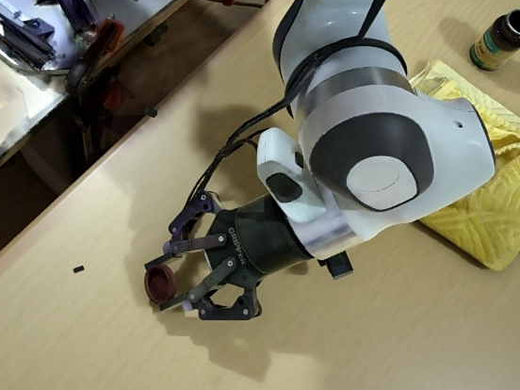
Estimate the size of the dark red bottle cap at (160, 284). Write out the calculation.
Physical size ≈ 4.2 cm
Edge pixels: (160, 264), (160, 304)
Apparent size = 304 − 264 = 40 px
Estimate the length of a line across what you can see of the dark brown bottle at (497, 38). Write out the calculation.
Physical size ≈ 4.6 cm
Edge pixels: (487, 28), (514, 54)
Apparent size = √((514 − 487)² + (54 − 28)²) = 37 px
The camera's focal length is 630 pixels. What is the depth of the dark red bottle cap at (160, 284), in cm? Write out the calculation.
Depth = focal length × physical size ÷ apparent size = 630 × 4.2 ÷ 40 = 66.2 cm
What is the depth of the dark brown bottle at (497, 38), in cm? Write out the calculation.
Depth = focal length × physical size ÷ apparent size = 630 × 4.6 ÷ 37 = 78.3 cm
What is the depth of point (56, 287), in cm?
68.6
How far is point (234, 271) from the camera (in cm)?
61.7
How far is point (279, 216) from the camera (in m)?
0.57
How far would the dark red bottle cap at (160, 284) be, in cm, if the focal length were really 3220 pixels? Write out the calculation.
Depth = focal length × physical size ÷ apparent size = 3220 × 4.2 ÷ 40 = 338.1 cm
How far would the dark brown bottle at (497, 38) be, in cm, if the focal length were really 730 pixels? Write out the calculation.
Depth = focal length × physical size ÷ apparent size = 730 × 4.6 ÷ 37 = 90.8 cm
